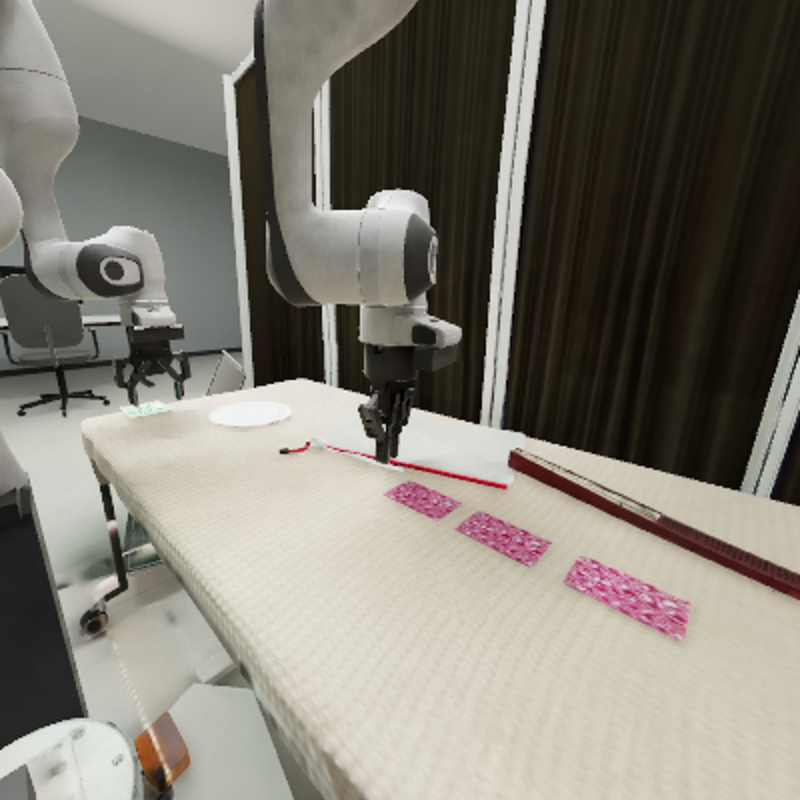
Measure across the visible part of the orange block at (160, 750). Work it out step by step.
Actual size ≈ 12.0 cm
Endpoints: (148, 726), (174, 779)
Apparent size = sqrt((174 - 148)^2 + (779 - 726)^2) = 59 px
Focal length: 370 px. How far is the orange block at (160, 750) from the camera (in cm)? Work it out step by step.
Depth = focal length * actual size / apparent size = 370 * 12.0 / 59 = 75.3 cm
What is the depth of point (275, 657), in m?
0.274
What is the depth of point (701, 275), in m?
0.658
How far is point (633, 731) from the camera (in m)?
0.230
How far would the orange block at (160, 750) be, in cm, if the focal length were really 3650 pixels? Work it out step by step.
Depth = focal length * actual size / apparent size = 3650 * 12.0 / 59 = 742.4 cm
